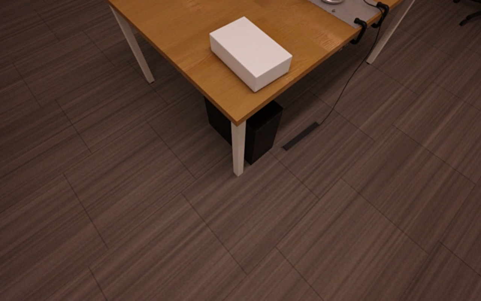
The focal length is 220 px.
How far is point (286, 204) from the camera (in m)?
1.349
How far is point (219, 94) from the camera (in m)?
0.775
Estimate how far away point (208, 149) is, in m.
1.504
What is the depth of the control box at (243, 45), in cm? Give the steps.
Physical size ≈ 27.3 cm
Edge pixels: (224, 26), (277, 78)
Size in the image = sqrt((277 - 224)^2 + (78 - 26)^2) = 74 px
Distance from the camera = focal length * physical size / size in the image = 220 * 27.3 / 74 = 81.2 cm
